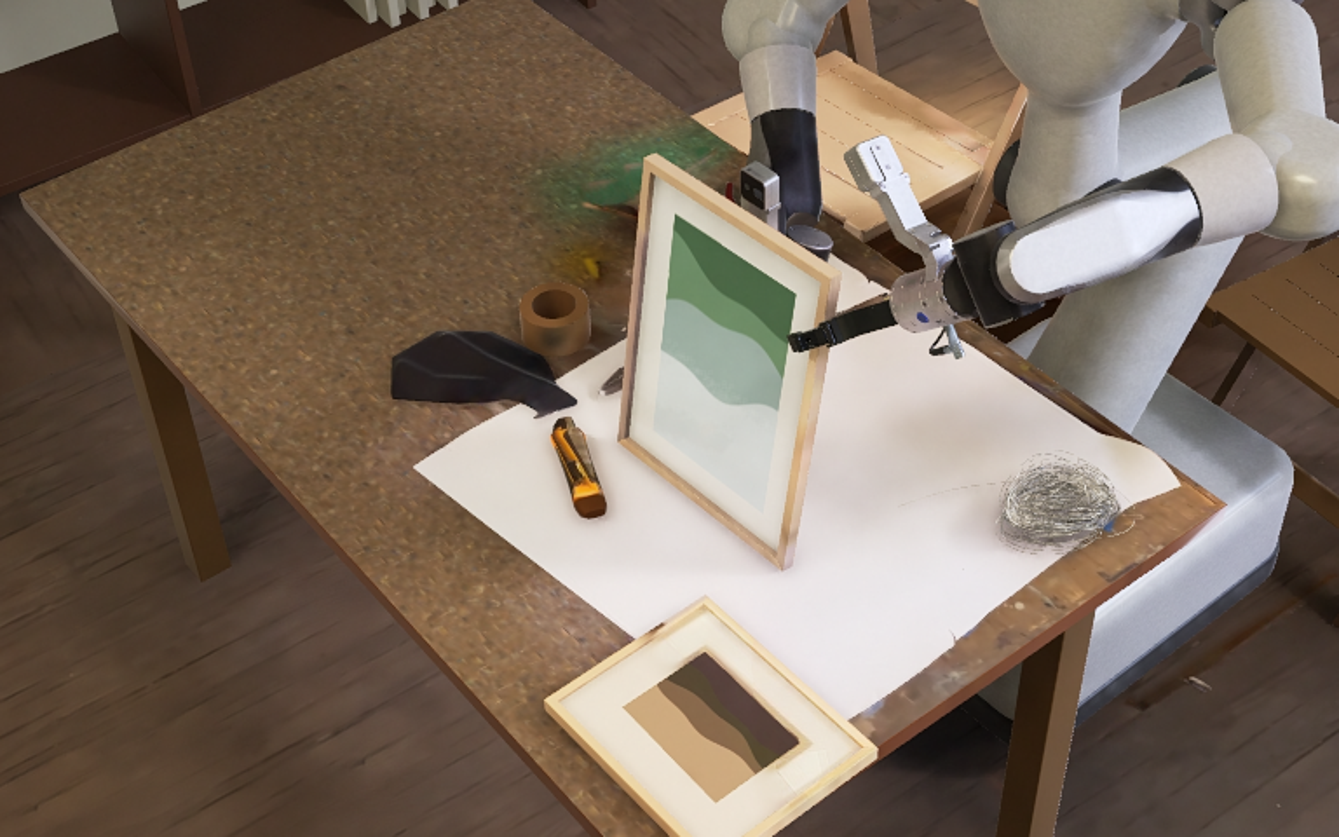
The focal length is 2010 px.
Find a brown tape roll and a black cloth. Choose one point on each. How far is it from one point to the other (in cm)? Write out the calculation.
Brown tape roll: pixel (558, 306), depth: about 247.2 cm
Black cloth: pixel (440, 372), depth: about 241.3 cm
Gap in the image plane: about 16.2 cm
Depth gap = 247.2 - 241.3 = 5.9 cm
Total distance = sqrt(gap in the image plane^2 + depth gap^2) = sqrt(16.2^2 + 5.9^2) = 17.2 cm
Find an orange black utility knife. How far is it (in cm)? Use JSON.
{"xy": [577, 464], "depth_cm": 227.5}
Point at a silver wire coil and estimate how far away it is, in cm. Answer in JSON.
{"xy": [1019, 496], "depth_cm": 221.0}
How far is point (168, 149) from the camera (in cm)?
276.2
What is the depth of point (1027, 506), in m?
2.197
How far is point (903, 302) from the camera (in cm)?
185.0
